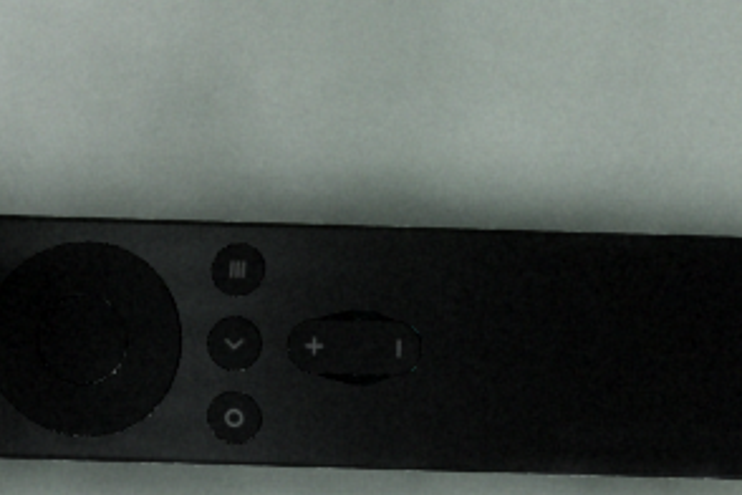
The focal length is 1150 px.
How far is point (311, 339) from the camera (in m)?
0.17
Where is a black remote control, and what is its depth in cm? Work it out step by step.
Position in the image: (672, 382)
Endpoints: (286, 466), (293, 222)
Size in the image = √((293 − 286)² + (466 − 222)²) = 244 px
True size ≈ 3.6 cm
Distance = focal length × true size ÷ size in the image = 1150 × 3.6 ÷ 244 = 17.0 cm
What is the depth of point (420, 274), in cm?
17.0
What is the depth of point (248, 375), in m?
0.17
